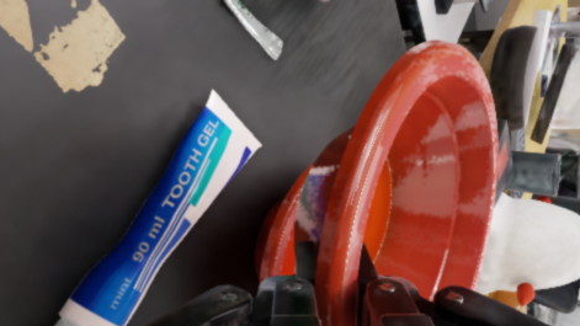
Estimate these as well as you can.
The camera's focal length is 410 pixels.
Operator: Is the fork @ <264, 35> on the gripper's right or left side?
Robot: Left
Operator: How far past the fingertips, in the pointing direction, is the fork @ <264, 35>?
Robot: 17.3 centimetres
